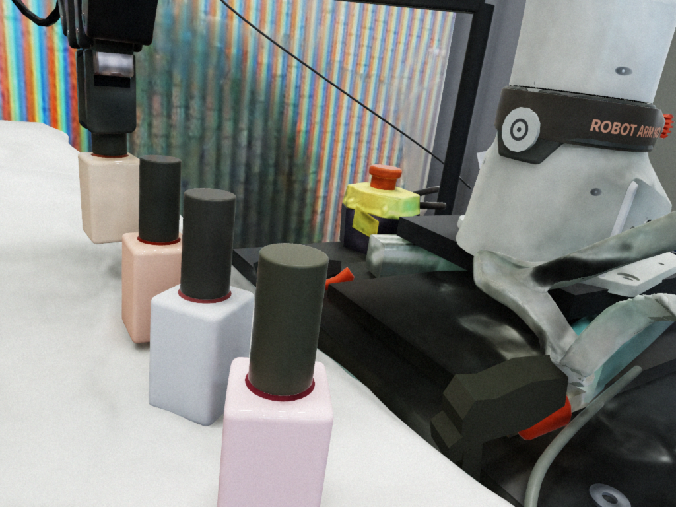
depth from camera for the grey-blue nail polish bottle near (x=184, y=383)
In inches, please. Roughly is fine.
~7 inches

Please verify whether the lens is less than 9 inches from the spot at (x=640, y=49). Answer yes or no.
no

What's the camera depth reading for the spot at (x=562, y=387) (inches)? Roughly is fine.
~12 inches

The spot at (x=12, y=140) and the spot at (x=169, y=166): which one is nearer to the camera?
the spot at (x=169, y=166)

Depth to the spot at (x=649, y=308), please. In inches, please. Roughly is fine.
~10 inches

